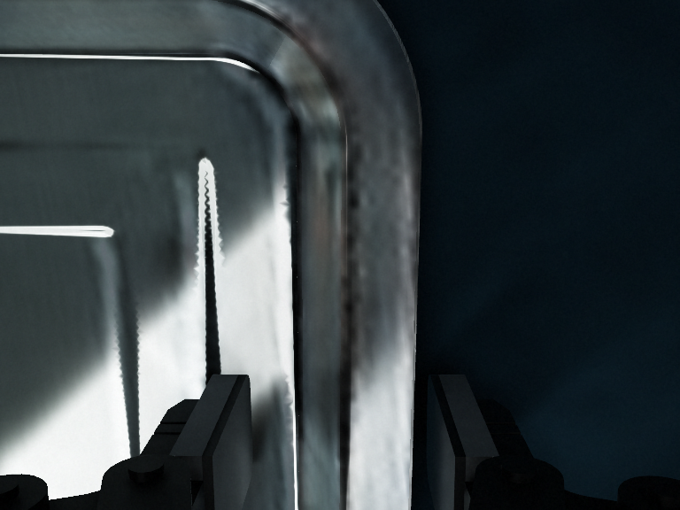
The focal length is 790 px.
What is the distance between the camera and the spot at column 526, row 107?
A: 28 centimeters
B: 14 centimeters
B
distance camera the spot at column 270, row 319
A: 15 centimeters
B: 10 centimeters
A
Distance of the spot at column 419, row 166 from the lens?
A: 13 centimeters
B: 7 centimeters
A
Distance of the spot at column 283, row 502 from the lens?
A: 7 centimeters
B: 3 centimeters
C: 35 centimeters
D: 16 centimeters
D
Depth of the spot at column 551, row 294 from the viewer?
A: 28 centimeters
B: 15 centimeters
B
